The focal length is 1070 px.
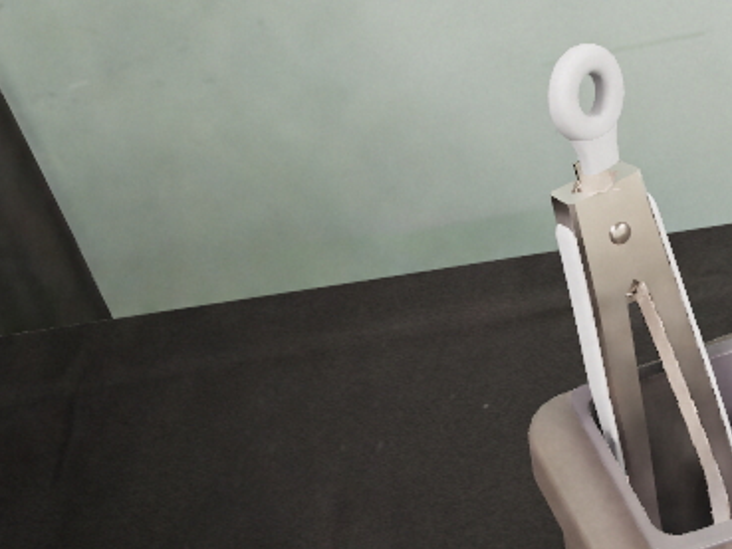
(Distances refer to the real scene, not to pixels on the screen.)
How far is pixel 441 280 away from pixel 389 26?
0.295 metres

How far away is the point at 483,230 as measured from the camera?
35.15 inches

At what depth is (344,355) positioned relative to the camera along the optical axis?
0.521 metres

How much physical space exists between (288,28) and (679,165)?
1.074 feet

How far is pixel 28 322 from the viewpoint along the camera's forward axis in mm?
909

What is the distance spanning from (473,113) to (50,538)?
0.480m

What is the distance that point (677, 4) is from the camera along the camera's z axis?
2.514 feet

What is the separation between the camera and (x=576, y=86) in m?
0.195

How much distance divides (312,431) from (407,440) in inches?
1.81

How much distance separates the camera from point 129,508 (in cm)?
47.2

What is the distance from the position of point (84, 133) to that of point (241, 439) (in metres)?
0.427

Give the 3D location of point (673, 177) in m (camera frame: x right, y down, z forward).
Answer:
(0.249, -0.079, 0.857)

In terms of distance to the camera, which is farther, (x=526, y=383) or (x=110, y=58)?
(x=110, y=58)

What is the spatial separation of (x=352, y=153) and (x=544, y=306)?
14.28 inches

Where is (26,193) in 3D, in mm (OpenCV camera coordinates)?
(-265, -64, 856)

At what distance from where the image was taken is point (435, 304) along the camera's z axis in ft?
1.760

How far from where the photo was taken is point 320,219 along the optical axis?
88.8 cm

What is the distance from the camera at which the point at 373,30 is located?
784 mm

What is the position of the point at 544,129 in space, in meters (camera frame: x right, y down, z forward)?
(0.140, -0.113, 0.832)
